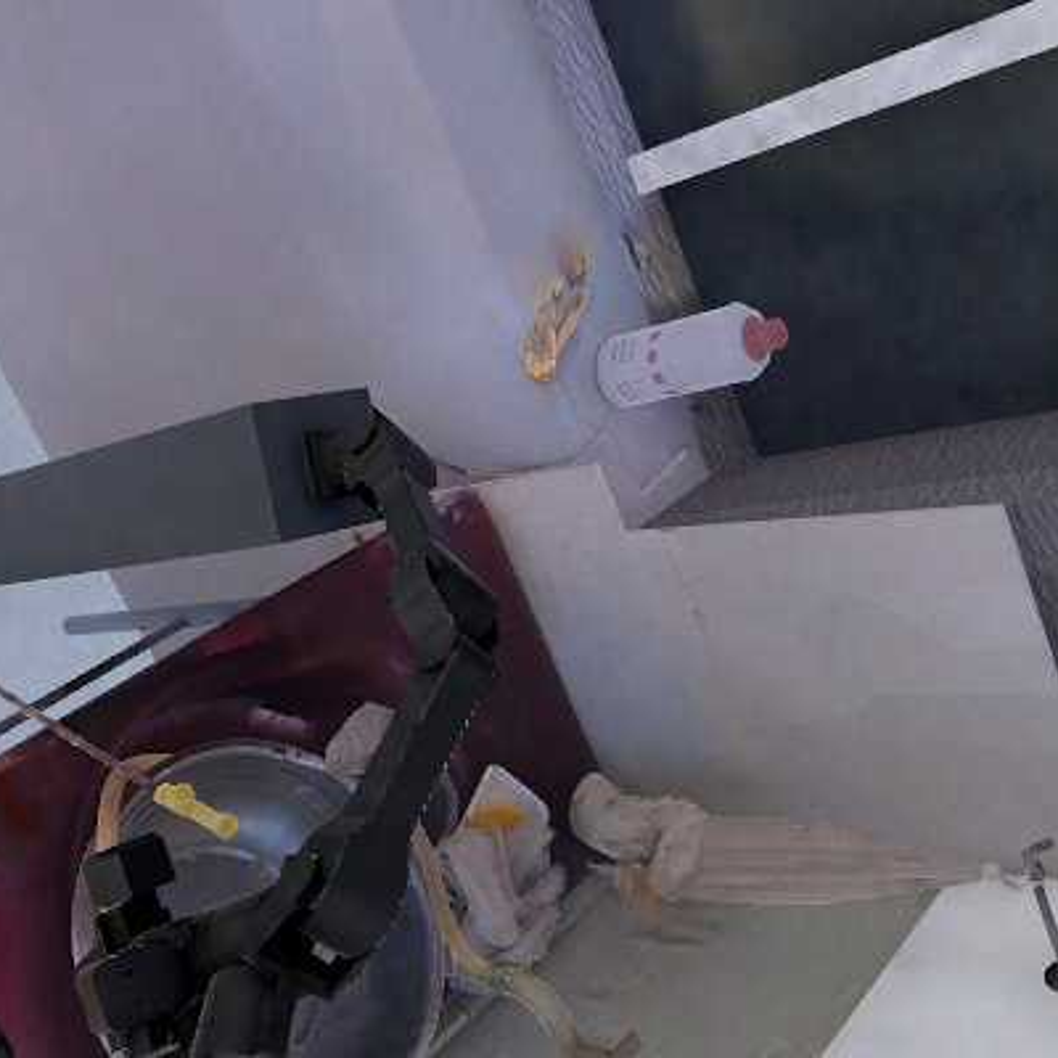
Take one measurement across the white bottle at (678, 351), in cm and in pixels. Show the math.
Physical span ≈ 7.5 cm
Edges: (671, 321), (689, 393)
Span in the image = √((689 - 671)² + (393 - 321)²) = 74 px
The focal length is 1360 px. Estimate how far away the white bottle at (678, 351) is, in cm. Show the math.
Depth = focal length × physical span / span in the image = 1360 × 7.5 / 74 = 137.8 cm
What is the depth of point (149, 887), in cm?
97.0
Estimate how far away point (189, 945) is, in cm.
92.8
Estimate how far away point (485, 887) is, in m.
1.383
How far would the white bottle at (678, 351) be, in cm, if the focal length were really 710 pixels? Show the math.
Depth = focal length × physical span / span in the image = 710 × 7.5 / 74 = 72.0 cm
